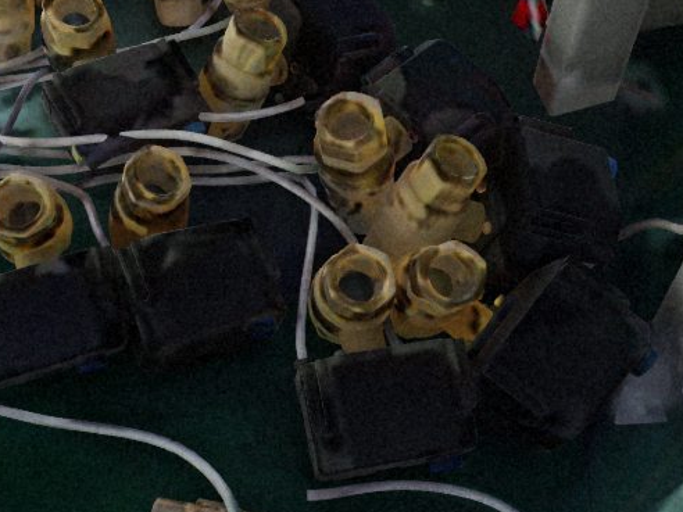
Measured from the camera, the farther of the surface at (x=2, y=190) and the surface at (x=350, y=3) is the surface at (x=350, y=3).
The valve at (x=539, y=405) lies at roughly 44.6 centimetres from the camera.
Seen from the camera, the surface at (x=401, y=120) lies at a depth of 51.8 centimetres.
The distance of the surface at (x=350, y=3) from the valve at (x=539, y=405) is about 22.0 centimetres.
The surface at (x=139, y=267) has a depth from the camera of 45.9 centimetres.
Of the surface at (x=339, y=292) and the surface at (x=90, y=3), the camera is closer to the surface at (x=339, y=292).
